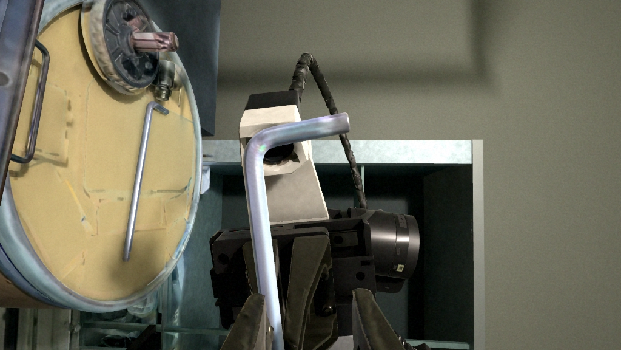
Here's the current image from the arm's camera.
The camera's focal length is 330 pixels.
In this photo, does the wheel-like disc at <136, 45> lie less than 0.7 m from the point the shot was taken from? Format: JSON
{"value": true}
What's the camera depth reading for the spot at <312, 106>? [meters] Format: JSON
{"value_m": 1.39}
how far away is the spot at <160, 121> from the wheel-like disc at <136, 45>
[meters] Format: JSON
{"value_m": 0.15}
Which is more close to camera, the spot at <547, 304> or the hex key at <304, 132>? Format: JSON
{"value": "hex key at <304, 132>"}
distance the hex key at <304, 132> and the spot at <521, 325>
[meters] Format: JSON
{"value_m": 1.50}
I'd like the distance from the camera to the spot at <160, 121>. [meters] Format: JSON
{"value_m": 0.52}
